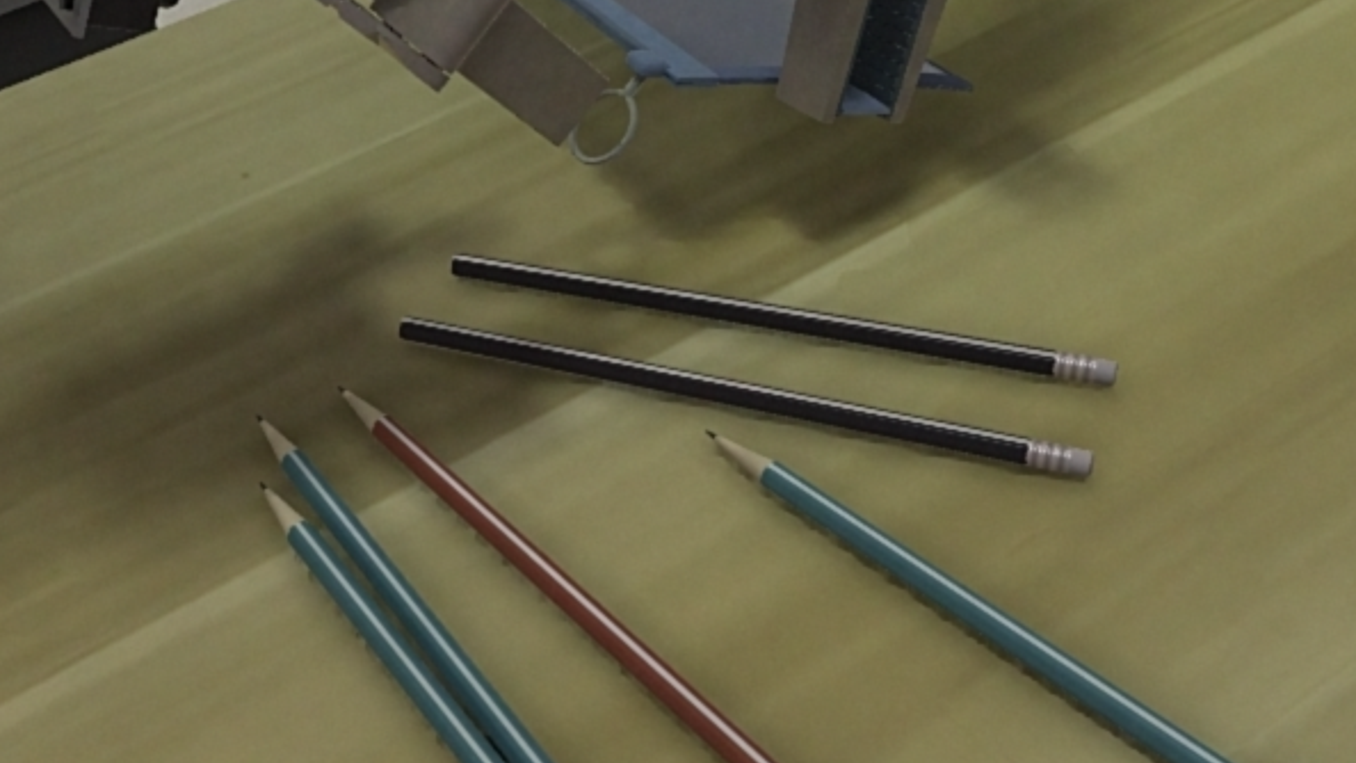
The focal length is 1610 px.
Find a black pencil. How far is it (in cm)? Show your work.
Position in the image: (644, 378)
Opposite edges: (400, 326), (1093, 465)
Apparent span = √((1093 - 400)² + (465 - 326)²) = 707 px
True span ≈ 18.7 cm
Distance = focal length · true span / apparent span = 1610 · 18.7 / 707 = 42.6 cm
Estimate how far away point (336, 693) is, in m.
0.37
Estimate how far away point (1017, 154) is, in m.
0.49
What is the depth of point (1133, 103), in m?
0.51
